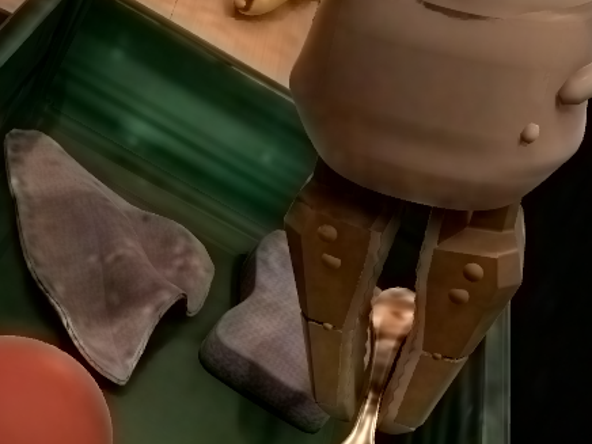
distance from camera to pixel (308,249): 41 centimetres.
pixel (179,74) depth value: 61 centimetres.
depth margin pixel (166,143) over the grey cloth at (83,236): 8 centimetres.
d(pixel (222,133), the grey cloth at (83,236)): 11 centimetres.
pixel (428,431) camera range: 53 centimetres.
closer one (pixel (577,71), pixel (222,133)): Pixel (577,71).
